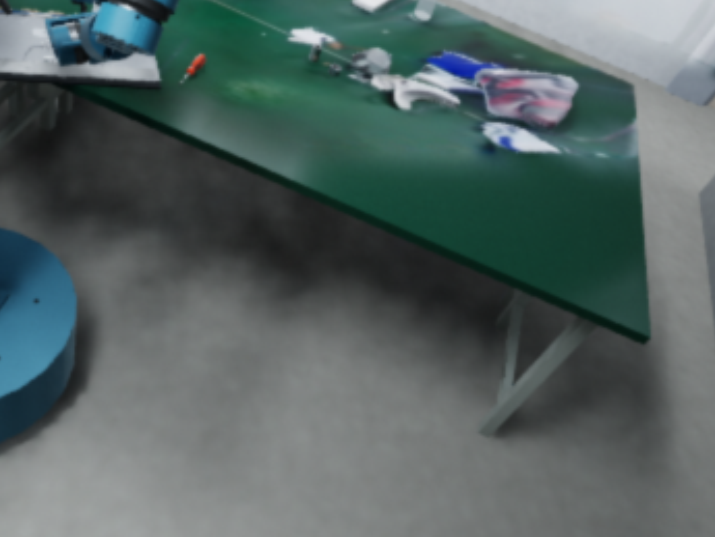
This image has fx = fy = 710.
[INFO] the water bottle at (425,7) observed depth: 2.36 meters.
[INFO] camera-to-plastic bag at (535,98) distance: 2.18 meters.
[INFO] pixel (289,376) range from camera: 2.24 meters.
[INFO] distance camera to pixel (334,123): 1.90 meters.
[INFO] camera range to pixel (463,125): 2.08 meters.
[INFO] sensor-to-pixel (359,459) distance: 2.14 meters.
[INFO] pixel (311,453) z distance from camera: 2.10 meters.
